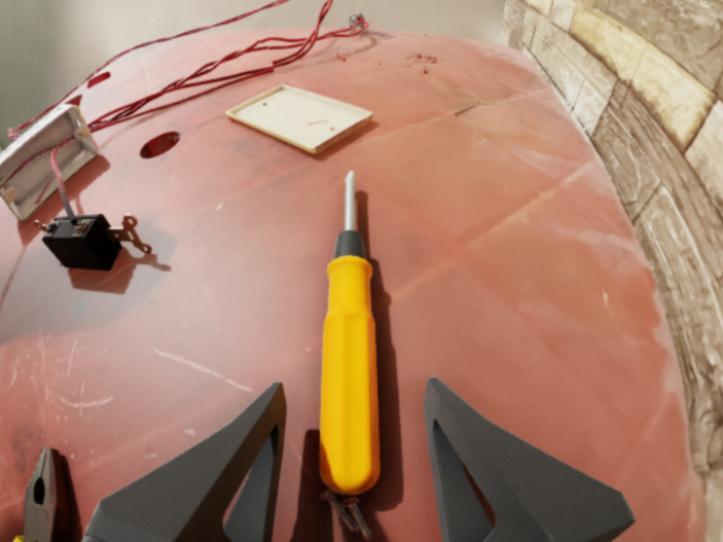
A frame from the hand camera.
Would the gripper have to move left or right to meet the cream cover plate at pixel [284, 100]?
It's left for the cream cover plate at pixel [284, 100].
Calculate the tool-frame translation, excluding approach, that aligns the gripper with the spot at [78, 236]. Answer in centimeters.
To center the spot at [78, 236] on the tool axis, the gripper moves 15.4 cm left and 4.5 cm up.
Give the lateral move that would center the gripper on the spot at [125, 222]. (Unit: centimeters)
For the spot at [125, 222]: 12.7 cm left.
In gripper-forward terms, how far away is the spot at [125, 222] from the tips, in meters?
Close to 0.068 m.
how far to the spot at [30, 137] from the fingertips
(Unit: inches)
Distance is 13.0 in.
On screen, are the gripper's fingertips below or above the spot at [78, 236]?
In the photo, the gripper's fingertips are below the spot at [78, 236].
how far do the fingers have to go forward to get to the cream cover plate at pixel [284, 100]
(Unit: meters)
The cream cover plate at pixel [284, 100] is 0.234 m ahead.
